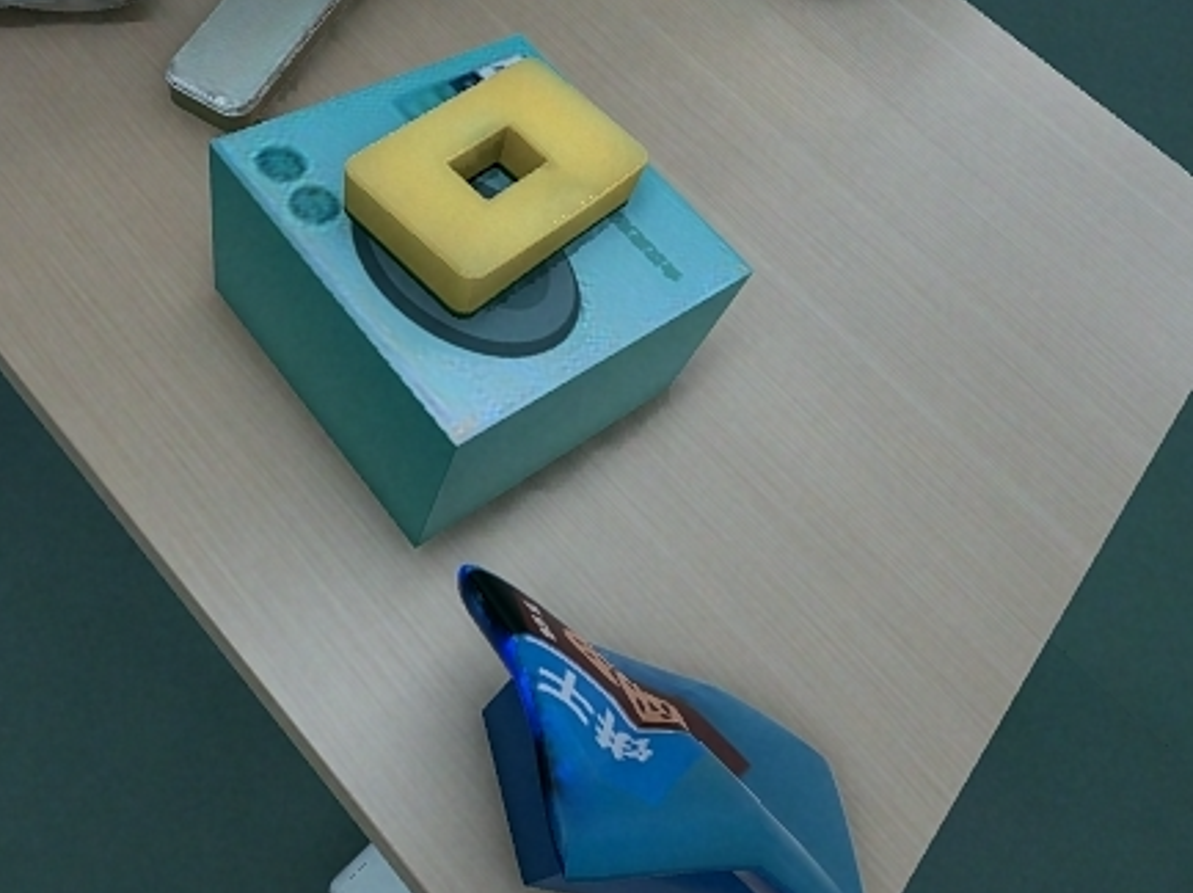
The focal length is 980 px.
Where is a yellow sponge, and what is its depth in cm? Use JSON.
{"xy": [467, 139], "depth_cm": 35.5}
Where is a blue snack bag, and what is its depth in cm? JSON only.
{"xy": [759, 822], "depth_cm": 27.5}
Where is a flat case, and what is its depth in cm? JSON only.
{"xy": [241, 86], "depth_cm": 47.4}
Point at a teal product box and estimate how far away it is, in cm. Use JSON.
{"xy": [398, 381], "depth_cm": 33.0}
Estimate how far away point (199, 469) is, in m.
0.392
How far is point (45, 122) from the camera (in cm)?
46.3
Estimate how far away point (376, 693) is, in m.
0.363
